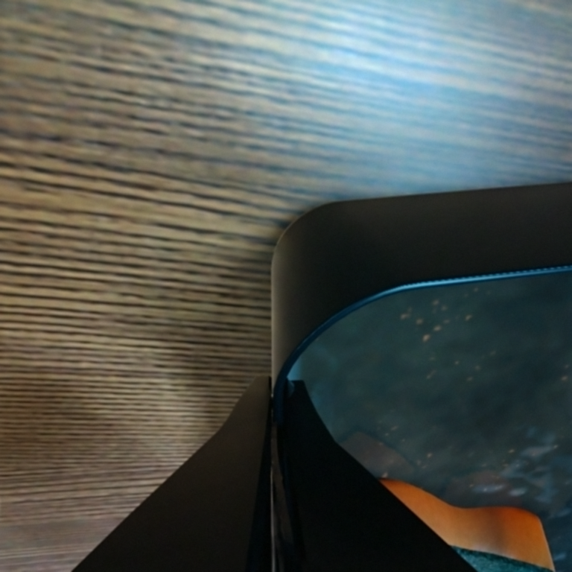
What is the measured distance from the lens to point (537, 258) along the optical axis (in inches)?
3.46

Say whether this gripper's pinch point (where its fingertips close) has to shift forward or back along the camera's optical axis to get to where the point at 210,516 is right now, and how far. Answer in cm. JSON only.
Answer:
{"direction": "back", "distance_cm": 6.1}

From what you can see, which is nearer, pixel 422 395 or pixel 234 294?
pixel 234 294

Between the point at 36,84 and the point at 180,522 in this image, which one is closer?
the point at 180,522

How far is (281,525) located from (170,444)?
107 millimetres

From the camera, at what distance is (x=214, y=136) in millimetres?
108

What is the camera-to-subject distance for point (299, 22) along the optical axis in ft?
0.32

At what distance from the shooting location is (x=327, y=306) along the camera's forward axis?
3.36 inches

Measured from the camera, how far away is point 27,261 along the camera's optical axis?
11.7cm

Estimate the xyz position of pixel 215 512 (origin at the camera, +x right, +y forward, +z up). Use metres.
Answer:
(-0.009, 0.065, -0.028)

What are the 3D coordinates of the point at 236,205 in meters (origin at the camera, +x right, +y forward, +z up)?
(-0.011, 0.118, 0.018)

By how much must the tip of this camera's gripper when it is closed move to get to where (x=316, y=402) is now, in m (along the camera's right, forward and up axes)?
(0.011, 0.026, -0.006)

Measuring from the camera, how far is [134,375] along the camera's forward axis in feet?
0.47

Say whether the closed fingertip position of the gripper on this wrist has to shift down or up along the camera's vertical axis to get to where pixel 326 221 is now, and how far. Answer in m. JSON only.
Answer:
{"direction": "up", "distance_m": 0.041}

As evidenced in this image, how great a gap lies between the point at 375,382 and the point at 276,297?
0.191ft

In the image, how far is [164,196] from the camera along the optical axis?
11.3cm

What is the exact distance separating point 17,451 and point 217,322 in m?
0.07

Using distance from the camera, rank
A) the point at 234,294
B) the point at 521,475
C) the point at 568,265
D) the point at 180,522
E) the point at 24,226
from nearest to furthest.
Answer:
the point at 180,522 < the point at 568,265 < the point at 24,226 < the point at 234,294 < the point at 521,475

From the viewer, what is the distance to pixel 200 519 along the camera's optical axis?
64 millimetres

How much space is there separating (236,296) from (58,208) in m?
0.05

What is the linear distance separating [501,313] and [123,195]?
0.10 meters

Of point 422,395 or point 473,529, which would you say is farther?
point 473,529

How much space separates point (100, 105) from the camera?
0.327 feet

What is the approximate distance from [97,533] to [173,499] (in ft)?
0.47

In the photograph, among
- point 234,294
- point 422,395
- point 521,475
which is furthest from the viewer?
point 521,475

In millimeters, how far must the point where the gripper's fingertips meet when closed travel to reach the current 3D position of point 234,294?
29

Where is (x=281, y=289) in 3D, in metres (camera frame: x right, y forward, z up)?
(-0.001, 0.104, -0.001)
